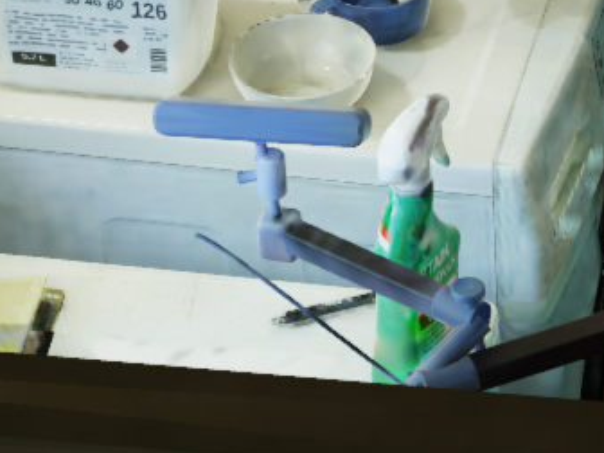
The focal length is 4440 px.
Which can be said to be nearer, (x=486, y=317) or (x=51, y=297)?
(x=486, y=317)

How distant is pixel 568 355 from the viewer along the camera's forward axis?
11.668ft

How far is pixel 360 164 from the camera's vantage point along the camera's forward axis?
13.660ft

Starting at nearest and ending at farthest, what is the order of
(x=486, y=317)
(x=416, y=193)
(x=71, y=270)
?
(x=486, y=317)
(x=416, y=193)
(x=71, y=270)

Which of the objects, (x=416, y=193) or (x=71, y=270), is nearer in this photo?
(x=416, y=193)

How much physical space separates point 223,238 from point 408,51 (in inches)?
10.03

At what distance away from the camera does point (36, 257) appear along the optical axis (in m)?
4.183

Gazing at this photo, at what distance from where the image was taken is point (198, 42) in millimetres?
4232

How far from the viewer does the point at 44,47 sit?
4.230m

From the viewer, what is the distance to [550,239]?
4.206 m

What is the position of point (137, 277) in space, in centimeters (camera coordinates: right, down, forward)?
(-15.4, 4.8, 415.1)

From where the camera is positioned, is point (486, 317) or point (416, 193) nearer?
point (486, 317)

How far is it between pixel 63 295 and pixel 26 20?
275 mm

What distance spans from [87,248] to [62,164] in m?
0.102

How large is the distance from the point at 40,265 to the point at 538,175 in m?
0.475

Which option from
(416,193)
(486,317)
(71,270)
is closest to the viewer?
(486,317)

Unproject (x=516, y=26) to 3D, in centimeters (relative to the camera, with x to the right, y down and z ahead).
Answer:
(20.8, -19.4, 430.5)

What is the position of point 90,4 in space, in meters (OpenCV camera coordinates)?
(-0.199, -0.209, 4.187)

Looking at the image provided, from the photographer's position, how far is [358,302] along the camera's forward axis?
409.2 centimetres

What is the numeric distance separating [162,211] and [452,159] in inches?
11.83

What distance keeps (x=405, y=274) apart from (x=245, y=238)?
691 millimetres

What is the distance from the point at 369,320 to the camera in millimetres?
4083

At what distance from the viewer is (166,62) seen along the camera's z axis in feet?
13.807
